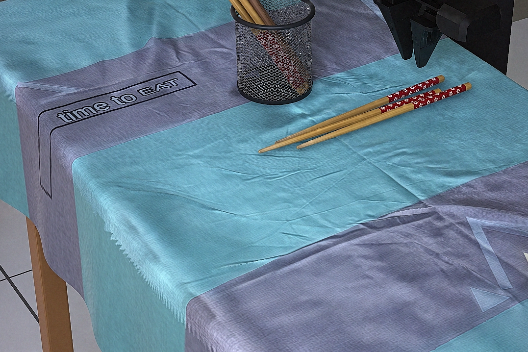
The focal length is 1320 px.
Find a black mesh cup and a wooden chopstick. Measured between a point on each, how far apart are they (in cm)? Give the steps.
Black mesh cup: pixel (271, 92), depth ≈ 147.9 cm
Wooden chopstick: pixel (417, 87), depth ≈ 148.1 cm
Difference in the image plane ≈ 16.4 cm
Depth difference = 148.1 - 147.9 = 0.2 cm
Distance = √(difference in the image plane² + depth difference²) = √(16.4² + 0.2²) = 16.4 cm
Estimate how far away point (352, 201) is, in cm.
130.0
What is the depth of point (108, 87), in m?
1.490
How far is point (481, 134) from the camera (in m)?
1.410
